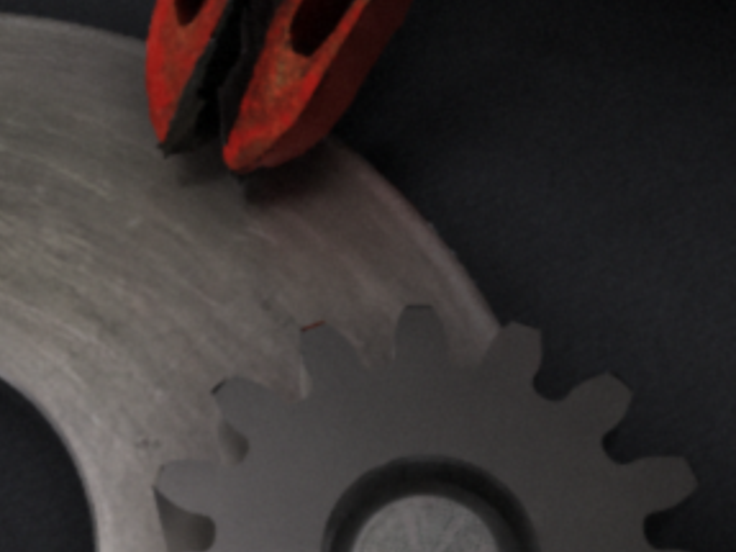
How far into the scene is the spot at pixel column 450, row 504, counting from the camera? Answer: I'd say 10.9cm.
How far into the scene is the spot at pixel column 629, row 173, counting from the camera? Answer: I'd say 16.7cm.
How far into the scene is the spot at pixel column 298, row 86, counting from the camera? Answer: I'd say 14.2cm.
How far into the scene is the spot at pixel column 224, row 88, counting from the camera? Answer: I'd say 14.3cm.
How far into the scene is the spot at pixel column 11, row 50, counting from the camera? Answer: I'd say 16.4cm.
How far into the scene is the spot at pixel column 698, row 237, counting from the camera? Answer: I'd say 16.3cm.
